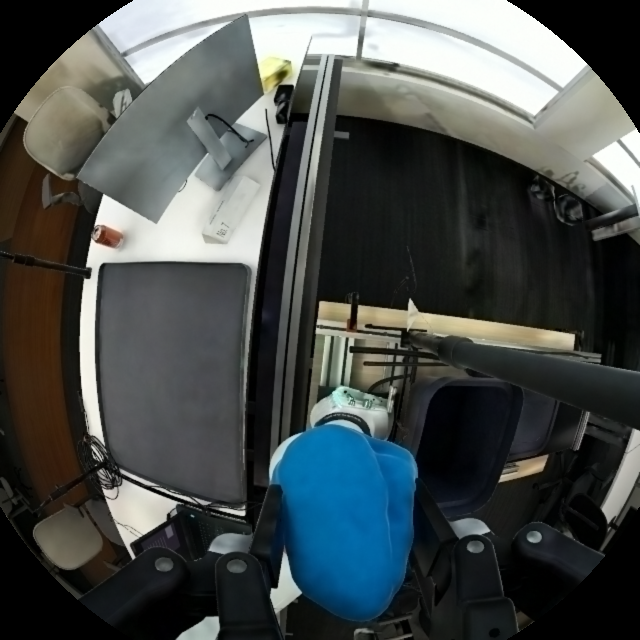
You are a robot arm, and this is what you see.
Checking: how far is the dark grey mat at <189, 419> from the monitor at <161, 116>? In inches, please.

approximately 32.7 inches

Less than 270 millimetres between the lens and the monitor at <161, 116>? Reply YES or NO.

NO

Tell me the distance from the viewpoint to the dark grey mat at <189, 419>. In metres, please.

approximately 0.688 metres

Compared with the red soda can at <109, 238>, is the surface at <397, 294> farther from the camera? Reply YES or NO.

YES

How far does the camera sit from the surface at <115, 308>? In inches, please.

approximately 27.2 inches

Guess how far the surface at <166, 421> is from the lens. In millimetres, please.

approximately 690 millimetres

